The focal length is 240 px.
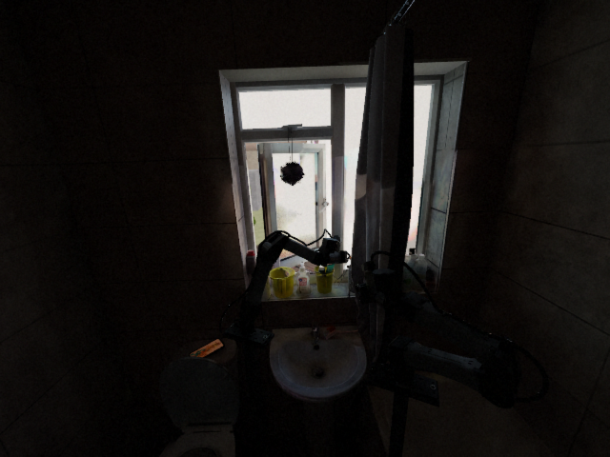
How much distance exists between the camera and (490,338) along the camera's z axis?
1.859ft

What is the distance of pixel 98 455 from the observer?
47.08 inches

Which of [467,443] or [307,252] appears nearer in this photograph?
[307,252]

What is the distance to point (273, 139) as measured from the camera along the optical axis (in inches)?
47.33

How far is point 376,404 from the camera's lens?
1167 millimetres

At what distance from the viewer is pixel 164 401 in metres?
1.18

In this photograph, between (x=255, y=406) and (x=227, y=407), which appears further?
(x=227, y=407)

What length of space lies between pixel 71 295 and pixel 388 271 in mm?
1386

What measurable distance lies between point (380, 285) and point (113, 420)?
5.387ft

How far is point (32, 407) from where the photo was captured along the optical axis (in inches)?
36.28

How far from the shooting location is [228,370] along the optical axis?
1.14 meters

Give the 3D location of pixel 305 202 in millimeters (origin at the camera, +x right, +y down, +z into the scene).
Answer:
(3, -173, 1576)

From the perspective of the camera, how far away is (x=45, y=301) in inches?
38.61

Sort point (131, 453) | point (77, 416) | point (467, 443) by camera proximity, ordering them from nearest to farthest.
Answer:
point (77, 416) < point (467, 443) < point (131, 453)

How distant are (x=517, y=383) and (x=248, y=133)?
1.29m

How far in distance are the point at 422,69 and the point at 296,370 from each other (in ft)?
5.04

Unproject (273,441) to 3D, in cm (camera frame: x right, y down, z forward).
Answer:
(-20.7, 138.1, 154.4)
